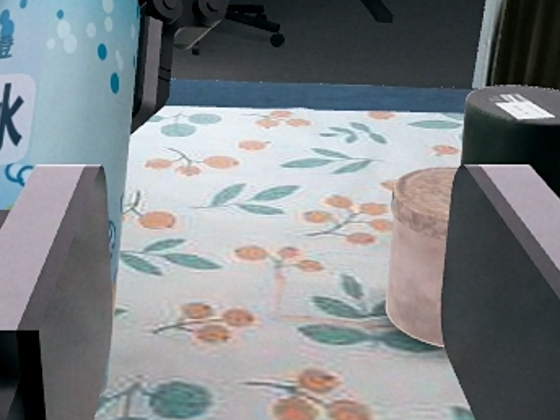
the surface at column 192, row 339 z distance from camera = 53.0 cm
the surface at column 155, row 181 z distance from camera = 73.3 cm
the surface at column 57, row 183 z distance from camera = 9.5 cm
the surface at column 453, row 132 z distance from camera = 86.9 cm
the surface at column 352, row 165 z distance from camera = 78.4 cm
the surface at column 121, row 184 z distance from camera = 30.2 cm
